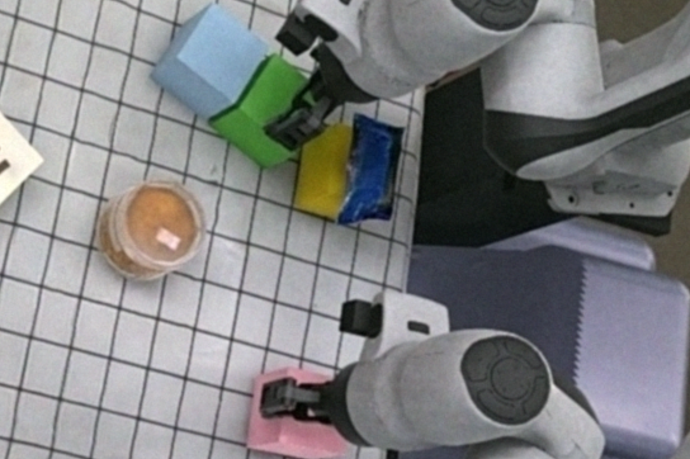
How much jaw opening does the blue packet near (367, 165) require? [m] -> Approximately 0.05m
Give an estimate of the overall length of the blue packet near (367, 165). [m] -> Approximately 0.09m
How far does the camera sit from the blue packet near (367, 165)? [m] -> Approximately 1.55m
